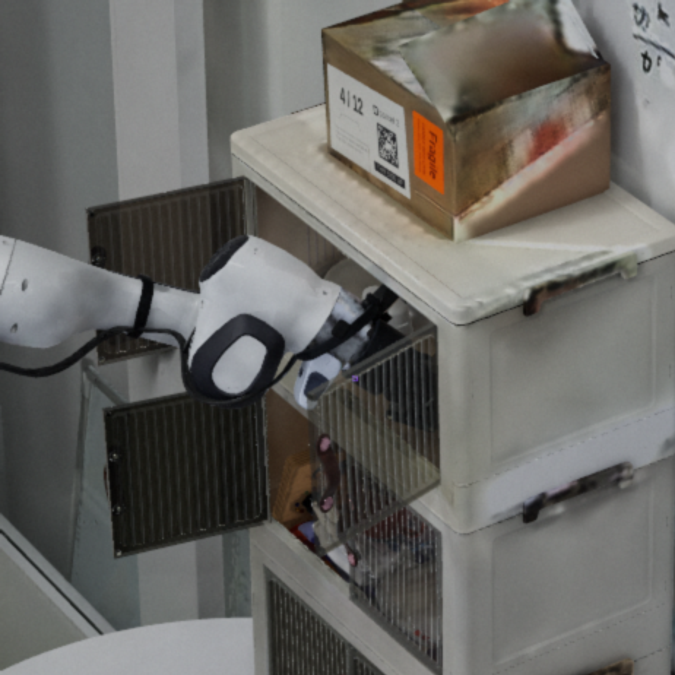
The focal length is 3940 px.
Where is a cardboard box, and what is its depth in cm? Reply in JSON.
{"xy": [507, 127], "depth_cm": 421.1}
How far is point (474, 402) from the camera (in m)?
4.195
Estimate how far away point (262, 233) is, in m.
4.534
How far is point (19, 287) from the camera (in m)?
4.172
